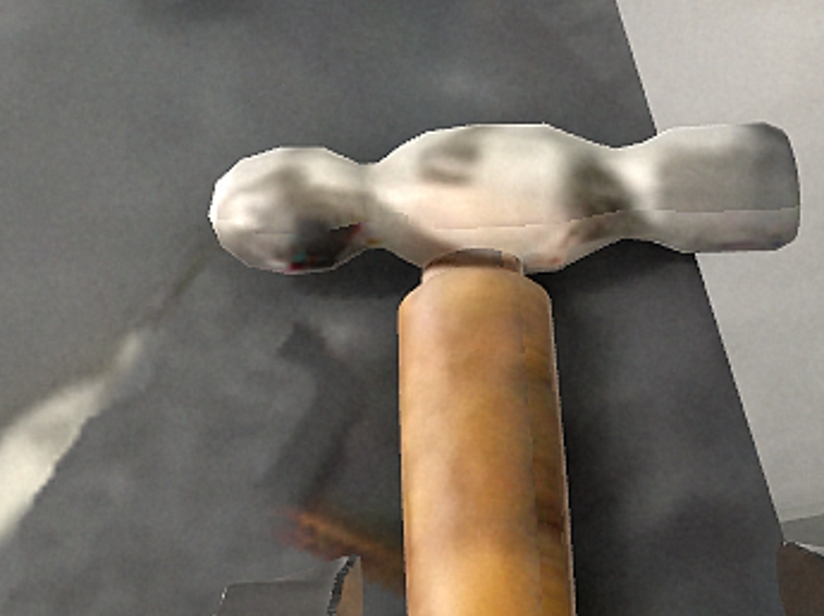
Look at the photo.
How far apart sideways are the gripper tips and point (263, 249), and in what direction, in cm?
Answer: 4.9 cm to the left
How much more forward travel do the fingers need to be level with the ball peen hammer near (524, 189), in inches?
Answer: 3.4 in
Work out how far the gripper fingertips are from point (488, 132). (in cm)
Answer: 10.8 cm
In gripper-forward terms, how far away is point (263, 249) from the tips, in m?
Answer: 0.085 m
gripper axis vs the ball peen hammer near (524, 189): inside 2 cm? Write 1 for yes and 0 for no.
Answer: 0
